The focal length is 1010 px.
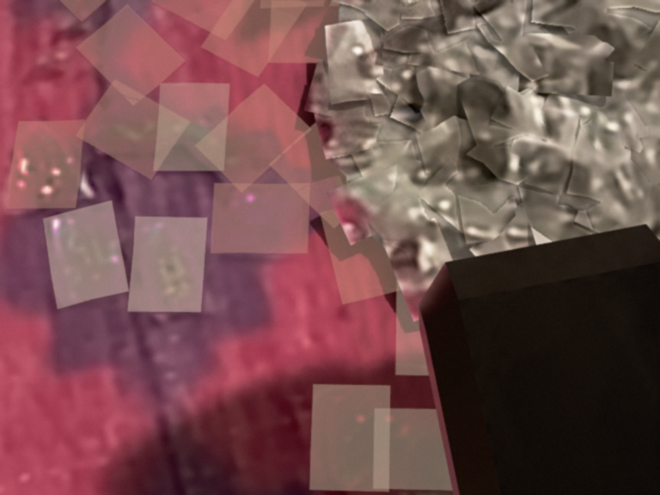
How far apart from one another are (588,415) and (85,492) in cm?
16.8

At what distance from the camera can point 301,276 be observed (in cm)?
28.4

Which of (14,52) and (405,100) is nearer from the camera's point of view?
(405,100)

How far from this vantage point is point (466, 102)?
0.274m

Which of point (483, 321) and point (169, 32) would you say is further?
point (169, 32)

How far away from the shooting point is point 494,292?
6.04 inches

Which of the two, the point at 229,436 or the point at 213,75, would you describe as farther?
the point at 213,75

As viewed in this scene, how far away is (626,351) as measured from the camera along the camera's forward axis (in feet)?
0.488

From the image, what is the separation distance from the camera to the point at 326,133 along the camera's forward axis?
11.33 inches

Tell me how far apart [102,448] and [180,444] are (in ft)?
0.071

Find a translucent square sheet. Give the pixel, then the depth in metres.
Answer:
[199,137], 0.297 metres

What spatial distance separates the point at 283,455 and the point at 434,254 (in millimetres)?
68

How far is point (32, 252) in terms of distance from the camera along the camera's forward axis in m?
0.293

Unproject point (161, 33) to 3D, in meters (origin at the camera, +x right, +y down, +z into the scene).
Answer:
(-0.052, -0.066, 0.310)

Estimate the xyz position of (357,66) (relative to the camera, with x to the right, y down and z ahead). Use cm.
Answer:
(0.8, -5.1, 28.5)

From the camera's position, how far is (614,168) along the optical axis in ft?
0.851

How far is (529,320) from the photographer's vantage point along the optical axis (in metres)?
0.152

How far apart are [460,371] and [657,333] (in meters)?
0.030
